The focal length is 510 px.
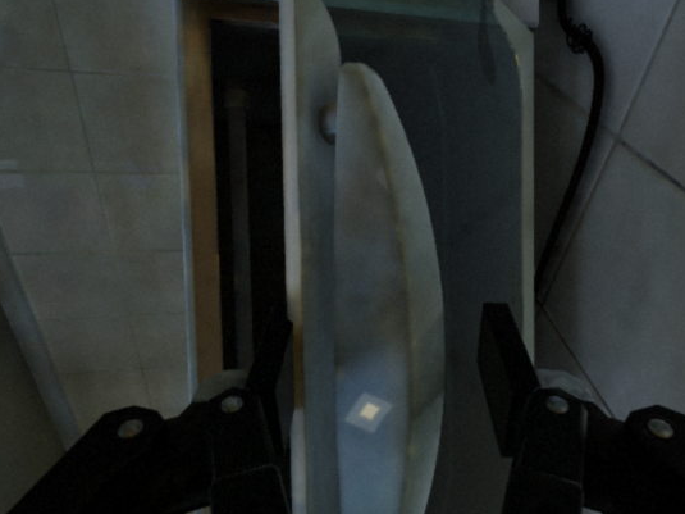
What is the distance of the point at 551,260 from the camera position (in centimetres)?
29.3

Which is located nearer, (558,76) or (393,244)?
(393,244)

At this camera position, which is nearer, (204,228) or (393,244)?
(393,244)

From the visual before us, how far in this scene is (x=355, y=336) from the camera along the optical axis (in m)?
0.123

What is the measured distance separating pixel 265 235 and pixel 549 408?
0.362 m

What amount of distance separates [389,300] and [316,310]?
0.091ft

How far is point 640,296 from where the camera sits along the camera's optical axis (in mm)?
223

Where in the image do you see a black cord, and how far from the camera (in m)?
[594, 114], 0.247 m

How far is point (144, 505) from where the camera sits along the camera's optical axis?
0.338 ft

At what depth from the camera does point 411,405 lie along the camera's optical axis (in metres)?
0.116

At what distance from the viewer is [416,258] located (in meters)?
0.119

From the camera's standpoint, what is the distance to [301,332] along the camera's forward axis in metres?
0.134

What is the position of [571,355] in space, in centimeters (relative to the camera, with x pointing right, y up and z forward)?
(12.8, -5.5, 27.5)

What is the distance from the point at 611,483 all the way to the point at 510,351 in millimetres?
35

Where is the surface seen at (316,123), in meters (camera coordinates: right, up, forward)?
(-0.006, 0.035, 0.139)

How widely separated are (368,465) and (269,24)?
0.209 metres

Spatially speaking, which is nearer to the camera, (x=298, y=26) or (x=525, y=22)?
(x=298, y=26)

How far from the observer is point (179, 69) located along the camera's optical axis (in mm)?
241
